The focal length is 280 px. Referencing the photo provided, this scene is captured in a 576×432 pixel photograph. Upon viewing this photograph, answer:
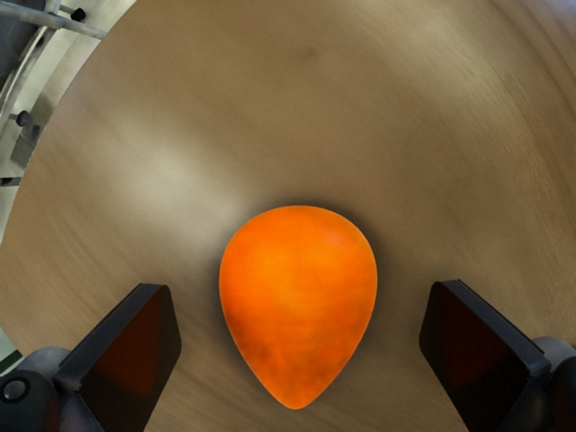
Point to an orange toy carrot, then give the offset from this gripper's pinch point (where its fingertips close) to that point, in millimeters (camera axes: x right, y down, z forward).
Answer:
[310,292], offset (1, -10, -16)

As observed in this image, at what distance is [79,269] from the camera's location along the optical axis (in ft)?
0.272

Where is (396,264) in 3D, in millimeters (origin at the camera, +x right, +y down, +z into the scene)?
(35, 16, 85)

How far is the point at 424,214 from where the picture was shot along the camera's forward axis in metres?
0.083

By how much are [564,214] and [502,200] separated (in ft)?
0.166

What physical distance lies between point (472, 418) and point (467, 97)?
9.6 cm

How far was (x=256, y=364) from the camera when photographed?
6.6 centimetres

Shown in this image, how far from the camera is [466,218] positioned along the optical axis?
0.084 metres

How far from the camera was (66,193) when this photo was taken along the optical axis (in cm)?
7.9

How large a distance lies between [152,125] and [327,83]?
0.183 feet

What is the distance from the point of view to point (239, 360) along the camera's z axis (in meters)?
0.089

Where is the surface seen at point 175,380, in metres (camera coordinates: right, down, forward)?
(-0.044, 0.065, 0.090)

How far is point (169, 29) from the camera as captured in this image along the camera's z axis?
0.072 meters

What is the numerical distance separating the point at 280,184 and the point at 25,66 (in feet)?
1.966

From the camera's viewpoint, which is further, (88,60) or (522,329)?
(522,329)

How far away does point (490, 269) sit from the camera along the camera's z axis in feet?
0.285
